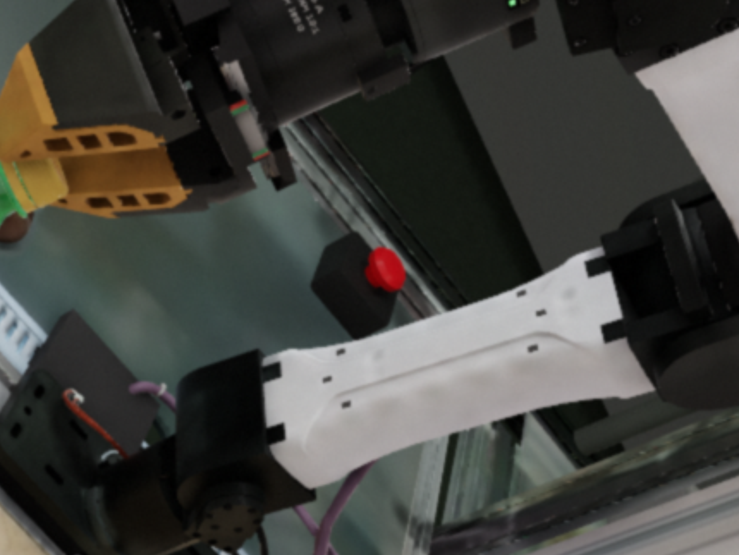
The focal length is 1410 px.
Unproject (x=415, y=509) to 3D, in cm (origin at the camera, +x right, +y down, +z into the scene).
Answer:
(3.5, 18.9, 118.2)

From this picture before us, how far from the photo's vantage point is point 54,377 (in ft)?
2.853

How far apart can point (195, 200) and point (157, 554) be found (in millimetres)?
354

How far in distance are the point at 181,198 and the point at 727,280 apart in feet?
0.924

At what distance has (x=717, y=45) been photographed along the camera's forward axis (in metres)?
0.531

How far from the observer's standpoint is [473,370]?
0.724 meters

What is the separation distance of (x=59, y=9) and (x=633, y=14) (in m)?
0.679

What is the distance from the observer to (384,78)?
20.00 inches

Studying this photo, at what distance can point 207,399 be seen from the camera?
0.776 metres

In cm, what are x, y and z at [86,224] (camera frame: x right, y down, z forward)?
(-20.0, -3.7, 98.5)

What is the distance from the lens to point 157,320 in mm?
1005

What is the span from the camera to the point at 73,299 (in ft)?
3.074

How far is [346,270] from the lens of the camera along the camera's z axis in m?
1.188

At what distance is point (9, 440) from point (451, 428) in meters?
0.252

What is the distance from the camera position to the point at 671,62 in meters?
0.536

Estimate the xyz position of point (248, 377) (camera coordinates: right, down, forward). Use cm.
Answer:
(-6.6, 5.4, 77.2)
